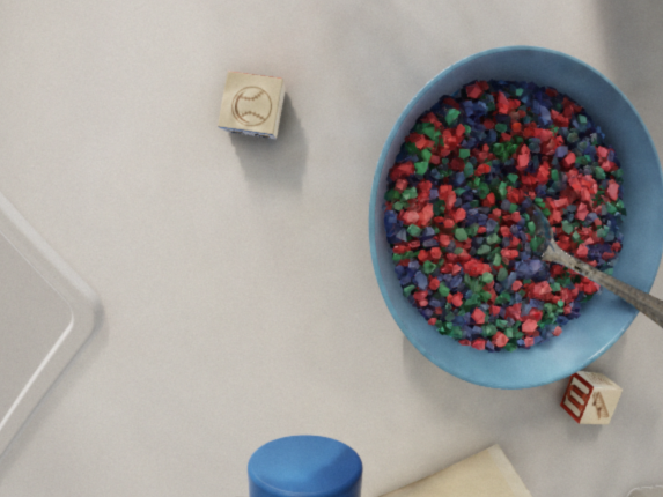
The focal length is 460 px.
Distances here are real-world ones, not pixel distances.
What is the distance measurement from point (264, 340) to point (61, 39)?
0.780 feet

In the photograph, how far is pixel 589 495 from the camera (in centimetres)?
32.2

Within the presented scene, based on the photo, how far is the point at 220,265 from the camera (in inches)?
10.56

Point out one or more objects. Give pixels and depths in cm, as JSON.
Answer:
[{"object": "wooden letter block", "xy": [583, 400], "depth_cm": 27.3}]

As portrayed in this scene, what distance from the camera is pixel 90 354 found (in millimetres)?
272

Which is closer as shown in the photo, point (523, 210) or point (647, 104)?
point (523, 210)

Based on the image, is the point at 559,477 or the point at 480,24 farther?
the point at 559,477

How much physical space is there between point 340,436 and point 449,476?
0.087 meters

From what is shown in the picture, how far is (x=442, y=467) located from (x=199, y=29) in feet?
1.113

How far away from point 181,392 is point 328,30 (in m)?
0.247

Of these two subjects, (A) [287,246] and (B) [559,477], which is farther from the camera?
(B) [559,477]

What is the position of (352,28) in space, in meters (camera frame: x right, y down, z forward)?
(0.014, -0.131, 0.250)

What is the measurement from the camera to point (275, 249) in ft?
0.882

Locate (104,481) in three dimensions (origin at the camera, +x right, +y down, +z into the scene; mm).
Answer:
(-175, 180, 290)

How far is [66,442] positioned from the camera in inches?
11.13

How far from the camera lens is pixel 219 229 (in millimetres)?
265

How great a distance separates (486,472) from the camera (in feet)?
0.914

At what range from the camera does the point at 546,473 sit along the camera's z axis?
312mm
